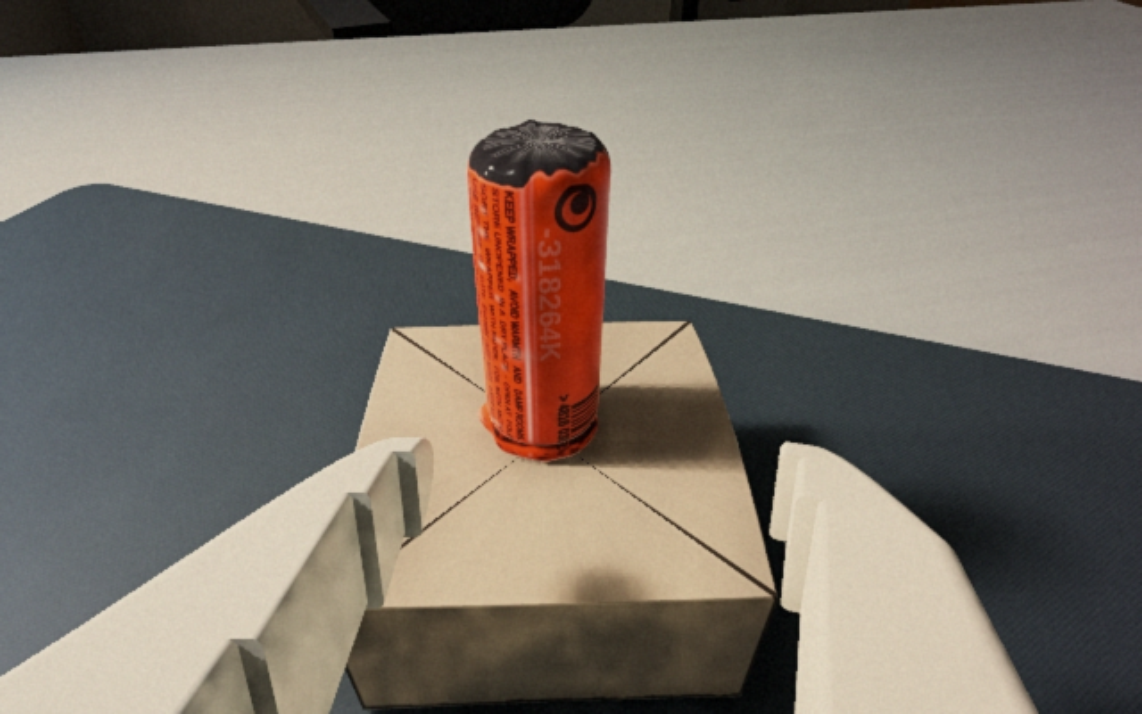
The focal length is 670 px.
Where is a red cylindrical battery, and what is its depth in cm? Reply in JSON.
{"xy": [541, 218], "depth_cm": 8.5}
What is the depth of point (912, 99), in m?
0.354
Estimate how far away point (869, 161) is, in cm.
29.4
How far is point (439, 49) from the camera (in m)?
0.412
